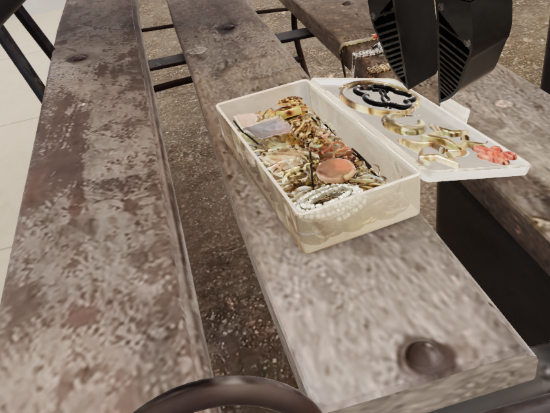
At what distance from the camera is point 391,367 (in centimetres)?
23.3

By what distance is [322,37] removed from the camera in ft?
1.98

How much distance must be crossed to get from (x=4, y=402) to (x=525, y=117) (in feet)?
1.13

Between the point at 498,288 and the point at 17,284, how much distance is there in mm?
573

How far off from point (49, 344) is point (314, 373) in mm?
127

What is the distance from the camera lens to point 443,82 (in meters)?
0.30

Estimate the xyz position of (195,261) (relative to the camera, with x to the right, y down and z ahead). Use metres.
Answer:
(-0.144, 0.099, 1.049)

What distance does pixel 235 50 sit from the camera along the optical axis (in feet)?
1.86

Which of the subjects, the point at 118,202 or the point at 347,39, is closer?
the point at 118,202

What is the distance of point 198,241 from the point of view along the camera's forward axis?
109.5cm

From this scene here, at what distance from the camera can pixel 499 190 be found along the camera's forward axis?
32.1 centimetres

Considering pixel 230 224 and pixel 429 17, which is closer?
pixel 429 17

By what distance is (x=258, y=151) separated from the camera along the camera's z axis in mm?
374

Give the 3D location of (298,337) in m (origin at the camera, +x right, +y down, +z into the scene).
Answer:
(0.010, 0.058, 0.253)

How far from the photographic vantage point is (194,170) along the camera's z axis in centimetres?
130.8

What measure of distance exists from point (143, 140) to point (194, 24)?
0.892ft

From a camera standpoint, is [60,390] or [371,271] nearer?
[60,390]
